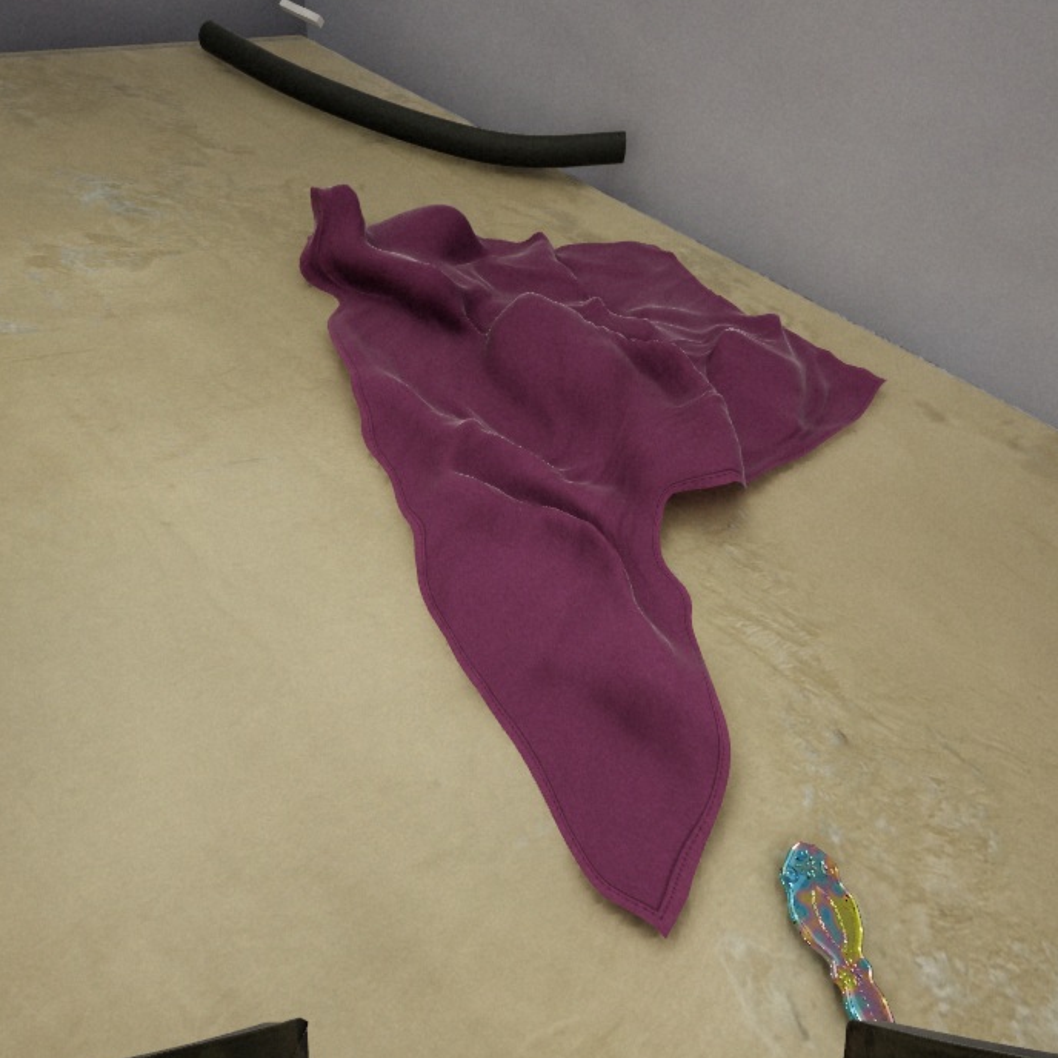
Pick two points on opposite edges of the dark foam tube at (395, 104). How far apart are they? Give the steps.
Physical span ≈ 36.3 cm
Endpoints: (213, 56), (616, 164)
Span in pixels = √((616 - 213)² + (164 - 56)²) = 417 px
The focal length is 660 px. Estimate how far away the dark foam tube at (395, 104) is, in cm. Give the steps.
Distance from the camera = focal length × physical span / span in pixels = 660 × 36.3 / 417 = 57.5 cm
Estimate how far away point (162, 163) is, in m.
0.44
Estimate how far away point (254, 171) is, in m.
0.46
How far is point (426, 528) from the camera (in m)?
0.28
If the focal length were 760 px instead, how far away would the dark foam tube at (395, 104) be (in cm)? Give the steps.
Distance from the camera = focal length × physical span / span in pixels = 760 × 36.3 / 417 = 66.2 cm
